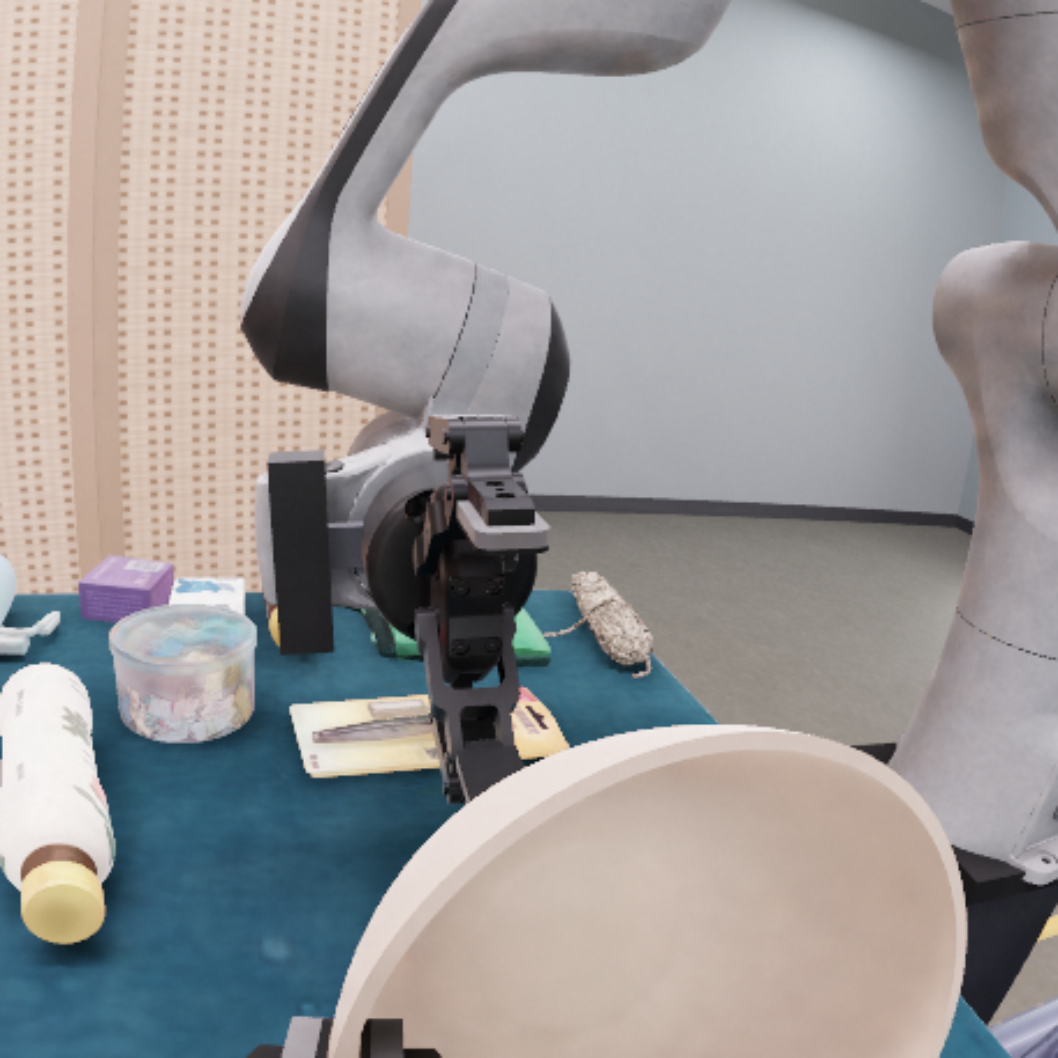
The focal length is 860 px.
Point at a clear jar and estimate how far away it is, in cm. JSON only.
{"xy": [160, 718], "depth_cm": 57.1}
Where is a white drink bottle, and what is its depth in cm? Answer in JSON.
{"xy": [52, 758], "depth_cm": 44.0}
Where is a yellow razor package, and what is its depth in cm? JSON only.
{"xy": [394, 744], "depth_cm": 58.7}
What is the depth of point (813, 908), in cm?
16.2
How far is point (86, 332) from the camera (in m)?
1.056
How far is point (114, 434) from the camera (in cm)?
112.1
